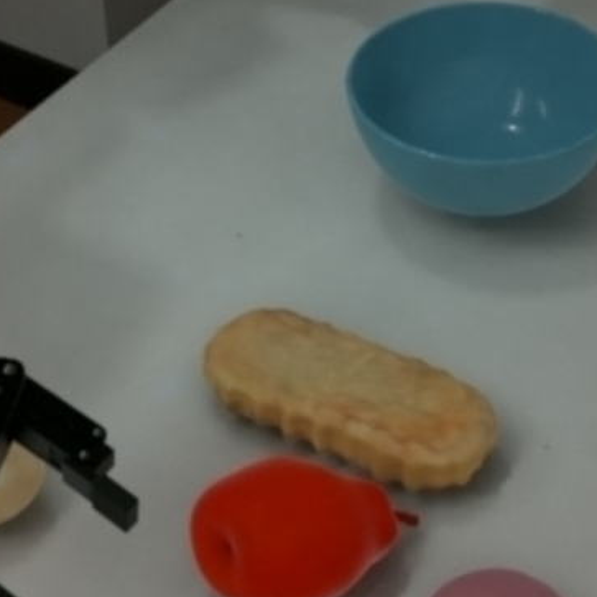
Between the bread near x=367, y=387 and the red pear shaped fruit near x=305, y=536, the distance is 12.3 centimetres.
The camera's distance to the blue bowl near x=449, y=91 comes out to 116.2 centimetres.
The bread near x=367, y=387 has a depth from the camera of 96.7 centimetres.
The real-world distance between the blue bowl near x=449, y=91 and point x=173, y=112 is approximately 16.4 centimetres.
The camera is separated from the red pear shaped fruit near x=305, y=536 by 86.3 centimetres.
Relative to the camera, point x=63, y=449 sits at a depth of 72.2 centimetres.
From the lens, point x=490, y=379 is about 101.8 centimetres away.
